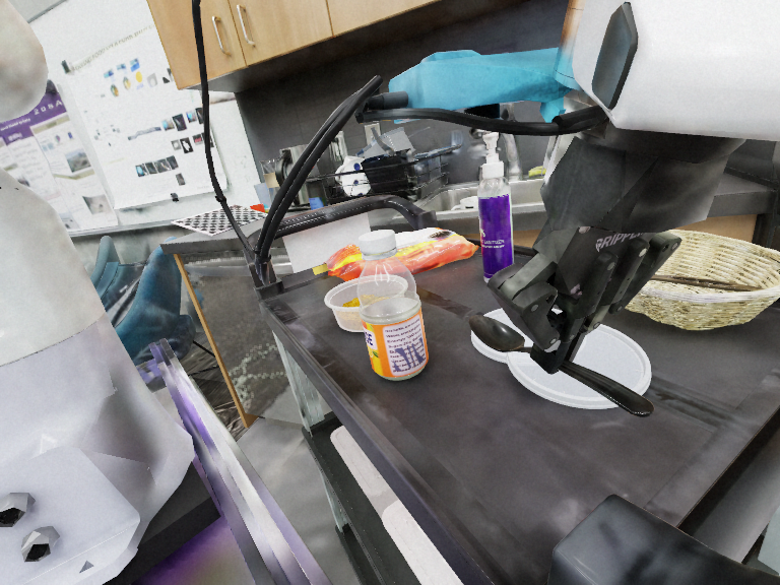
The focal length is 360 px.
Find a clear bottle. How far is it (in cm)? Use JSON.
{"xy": [402, 328], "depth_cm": 34.2}
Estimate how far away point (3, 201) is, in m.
0.20
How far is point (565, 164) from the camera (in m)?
0.17
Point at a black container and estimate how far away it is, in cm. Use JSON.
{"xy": [370, 164], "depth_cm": 115.3}
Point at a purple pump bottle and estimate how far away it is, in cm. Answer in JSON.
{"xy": [500, 197], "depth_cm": 49.3}
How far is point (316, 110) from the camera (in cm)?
149.6
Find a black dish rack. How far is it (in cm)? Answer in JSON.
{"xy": [412, 197], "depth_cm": 114.4}
